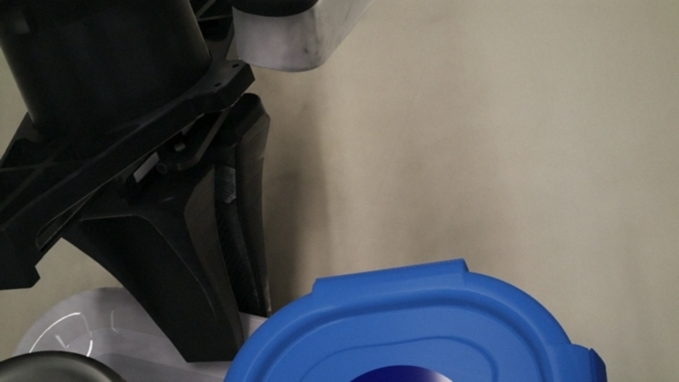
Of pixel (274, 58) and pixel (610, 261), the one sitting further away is pixel (610, 261).
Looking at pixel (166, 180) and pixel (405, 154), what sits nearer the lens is pixel (166, 180).
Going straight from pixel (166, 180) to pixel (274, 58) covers 6.6 cm.
